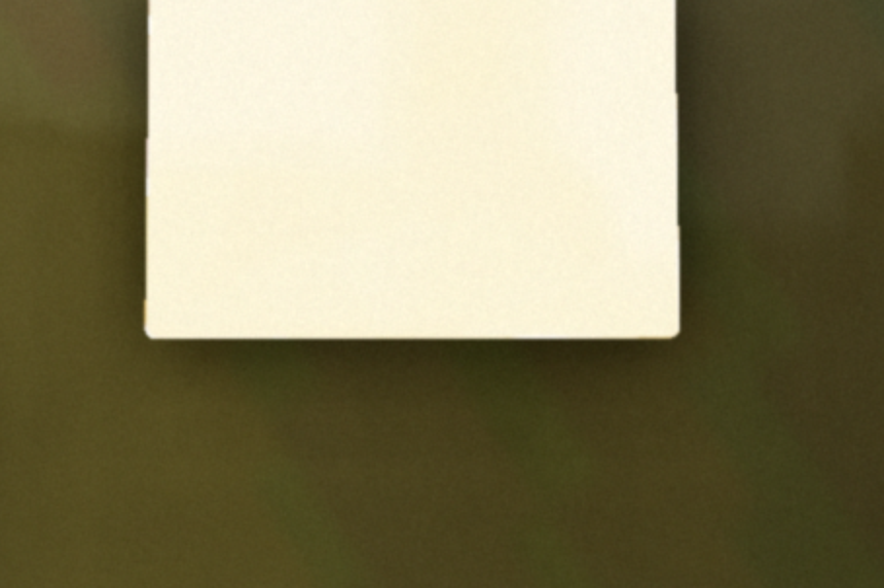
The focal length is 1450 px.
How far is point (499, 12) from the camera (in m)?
0.132
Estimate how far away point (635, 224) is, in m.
0.131
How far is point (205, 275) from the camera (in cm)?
13.0
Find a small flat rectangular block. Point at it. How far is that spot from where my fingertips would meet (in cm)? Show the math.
Where the fingertips would meet: pixel (487, 357), depth ≈ 10.1 cm
Small flat rectangular block: pixel (448, 201), depth ≈ 13.0 cm
Forward = object depth - fingertip depth = 13.0 - 10.1 = 2.9 cm
Right of the fingertips ≈ -0.2 cm
Down from the fingertips ≈ -1.0 cm
Total distance = sqrt(forward^2 + right^2 + down^2) = sqrt(2.9^2 + (-0.2)^2 + (-1.0)^2) = 3.1 cm
